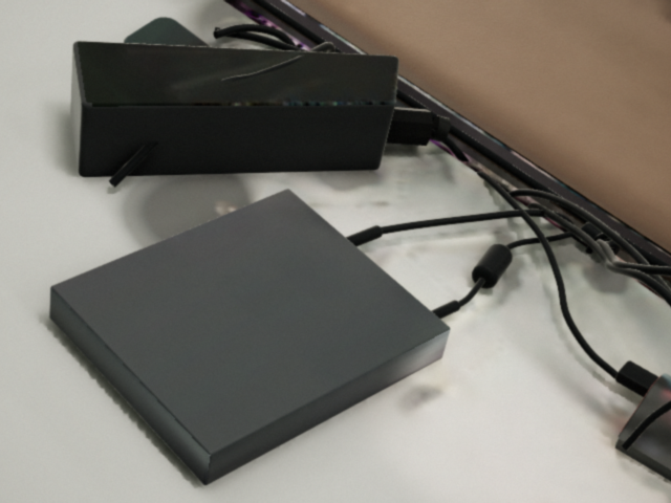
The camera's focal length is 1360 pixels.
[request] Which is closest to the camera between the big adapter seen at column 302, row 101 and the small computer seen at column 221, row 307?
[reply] The small computer.
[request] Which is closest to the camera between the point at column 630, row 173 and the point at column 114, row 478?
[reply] The point at column 114, row 478.
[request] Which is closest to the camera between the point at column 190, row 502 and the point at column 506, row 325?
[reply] The point at column 190, row 502.
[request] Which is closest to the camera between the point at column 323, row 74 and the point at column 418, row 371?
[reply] The point at column 418, row 371.
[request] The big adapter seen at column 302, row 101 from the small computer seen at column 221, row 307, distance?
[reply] 172 mm.
